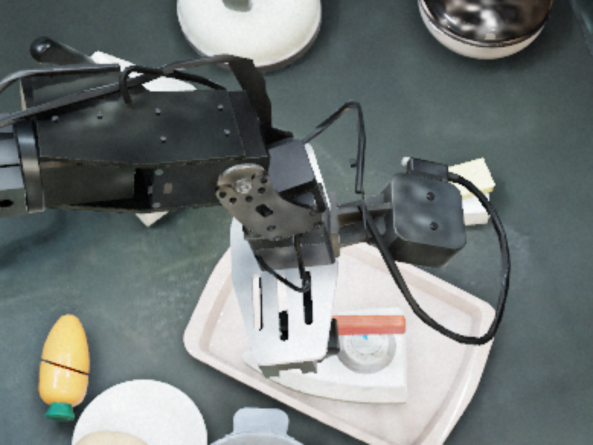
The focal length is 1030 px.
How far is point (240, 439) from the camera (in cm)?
73.5
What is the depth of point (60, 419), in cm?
77.0
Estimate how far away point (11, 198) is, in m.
0.483
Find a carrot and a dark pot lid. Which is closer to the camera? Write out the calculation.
Carrot: at (63, 357), depth ≈ 76.2 cm
Dark pot lid: at (480, 11), depth ≈ 88.5 cm
Compare the depths: 76.2 < 88.5
Closer to the camera: carrot
